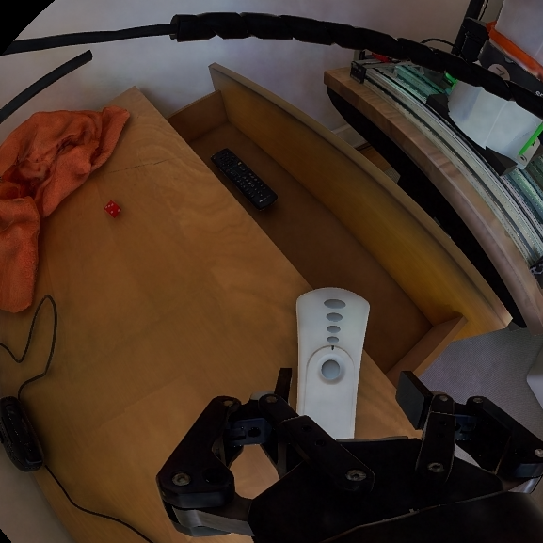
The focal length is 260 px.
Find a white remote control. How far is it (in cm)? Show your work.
Pixel: (333, 344)
Edges: (298, 364), (360, 364)
Span in the image = 360 - 298 = 62 px
Real span: about 4.7 cm
Depth = focal length * real span / span in the image = 260 * 4.7 / 62 = 19.7 cm
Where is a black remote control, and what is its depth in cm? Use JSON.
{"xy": [254, 194], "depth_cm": 49.3}
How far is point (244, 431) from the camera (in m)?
0.102
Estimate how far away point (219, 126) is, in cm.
59.4
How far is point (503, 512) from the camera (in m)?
0.024
